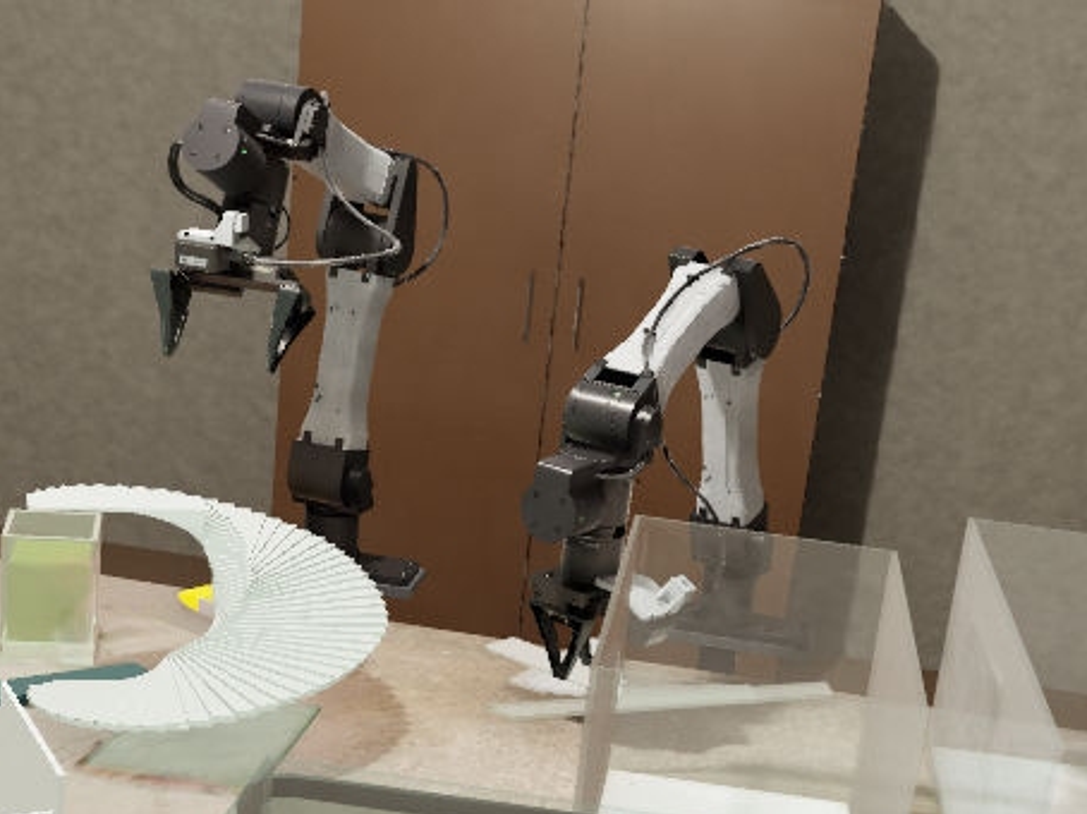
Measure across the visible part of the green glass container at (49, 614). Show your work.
True size ≈ 8.8 cm
Edge pixels: (0, 587), (100, 587)
Size in pixels = 100 − 0 = 100 px
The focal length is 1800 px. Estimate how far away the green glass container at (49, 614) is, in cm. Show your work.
Depth = focal length × true size / size in pixels = 1800 × 8.8 / 100 = 158.4 cm
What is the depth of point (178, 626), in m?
1.84
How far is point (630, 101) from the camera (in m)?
3.45
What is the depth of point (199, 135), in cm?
165.5
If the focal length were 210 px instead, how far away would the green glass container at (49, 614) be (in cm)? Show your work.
Depth = focal length × true size / size in pixels = 210 × 8.8 / 100 = 18.5 cm
